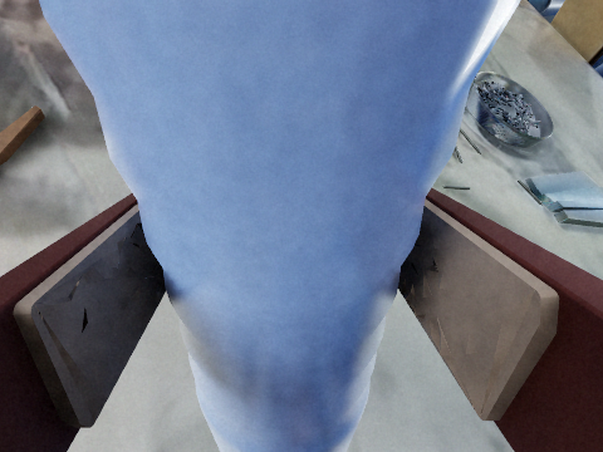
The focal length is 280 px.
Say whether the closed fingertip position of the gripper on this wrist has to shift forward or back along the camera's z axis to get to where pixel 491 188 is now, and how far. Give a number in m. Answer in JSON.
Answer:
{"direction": "forward", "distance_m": 0.267}

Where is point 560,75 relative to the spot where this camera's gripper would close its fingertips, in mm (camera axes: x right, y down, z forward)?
(480, -280, 514)

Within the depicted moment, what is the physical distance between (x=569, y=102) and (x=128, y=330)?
0.72 metres

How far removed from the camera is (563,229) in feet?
1.14

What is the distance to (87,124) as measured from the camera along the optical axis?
0.641 ft

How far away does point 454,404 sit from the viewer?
20.4cm

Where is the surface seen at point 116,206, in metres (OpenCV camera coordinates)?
(-0.037, -0.004, 0.053)

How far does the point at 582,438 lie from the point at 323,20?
0.04 metres

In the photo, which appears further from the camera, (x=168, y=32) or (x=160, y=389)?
(x=160, y=389)

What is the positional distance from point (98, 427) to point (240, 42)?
18.3 centimetres

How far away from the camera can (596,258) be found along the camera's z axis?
0.34 metres

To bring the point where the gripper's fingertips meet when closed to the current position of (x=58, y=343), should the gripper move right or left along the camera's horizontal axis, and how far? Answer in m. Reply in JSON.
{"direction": "left", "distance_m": 0.023}

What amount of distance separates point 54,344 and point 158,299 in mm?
29

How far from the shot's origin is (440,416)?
0.20m

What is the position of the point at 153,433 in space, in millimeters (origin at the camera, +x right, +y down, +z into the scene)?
(-75, 105, 136)

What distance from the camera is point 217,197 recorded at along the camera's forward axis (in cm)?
2.7

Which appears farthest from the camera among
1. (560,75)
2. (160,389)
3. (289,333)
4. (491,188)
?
(560,75)

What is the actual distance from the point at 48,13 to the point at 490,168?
0.41 m

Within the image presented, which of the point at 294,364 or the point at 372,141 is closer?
the point at 372,141

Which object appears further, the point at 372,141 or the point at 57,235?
the point at 57,235

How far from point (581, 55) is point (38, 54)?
96.8 centimetres

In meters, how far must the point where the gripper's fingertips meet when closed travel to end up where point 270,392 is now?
0.03

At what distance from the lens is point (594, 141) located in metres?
0.49

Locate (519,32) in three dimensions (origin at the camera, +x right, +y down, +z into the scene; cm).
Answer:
(43.4, -39.3, 62.9)

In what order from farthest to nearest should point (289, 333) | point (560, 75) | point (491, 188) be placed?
1. point (560, 75)
2. point (491, 188)
3. point (289, 333)

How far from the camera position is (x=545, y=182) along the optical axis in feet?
1.21

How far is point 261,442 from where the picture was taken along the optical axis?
6.9cm
